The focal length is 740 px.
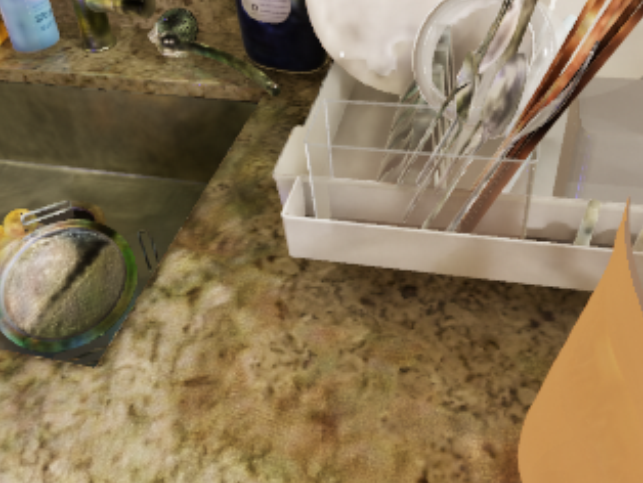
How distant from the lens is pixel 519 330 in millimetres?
551

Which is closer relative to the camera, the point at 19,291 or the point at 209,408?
the point at 209,408

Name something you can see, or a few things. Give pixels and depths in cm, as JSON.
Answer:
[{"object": "copper-brown utensil", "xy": [570, 70], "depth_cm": 41.6}]

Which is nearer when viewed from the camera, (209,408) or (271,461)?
(271,461)

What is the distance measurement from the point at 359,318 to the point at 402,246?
8.4 centimetres

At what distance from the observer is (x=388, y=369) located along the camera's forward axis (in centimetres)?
53.5

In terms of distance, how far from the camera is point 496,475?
0.472m

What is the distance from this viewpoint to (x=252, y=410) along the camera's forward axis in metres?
0.519

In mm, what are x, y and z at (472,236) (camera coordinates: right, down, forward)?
(99, -4, 490)

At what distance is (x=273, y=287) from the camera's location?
600 mm

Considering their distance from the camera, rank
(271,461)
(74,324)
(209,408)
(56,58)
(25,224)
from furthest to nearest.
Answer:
1. (56,58)
2. (25,224)
3. (74,324)
4. (209,408)
5. (271,461)

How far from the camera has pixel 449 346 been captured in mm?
545

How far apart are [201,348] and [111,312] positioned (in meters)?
0.248

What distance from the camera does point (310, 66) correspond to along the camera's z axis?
32.81 inches

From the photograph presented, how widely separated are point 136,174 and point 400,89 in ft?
1.396

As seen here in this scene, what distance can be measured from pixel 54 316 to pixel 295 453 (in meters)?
0.384

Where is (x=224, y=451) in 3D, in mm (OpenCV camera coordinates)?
(-63, 133, 498)

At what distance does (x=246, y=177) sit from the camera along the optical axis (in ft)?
2.328
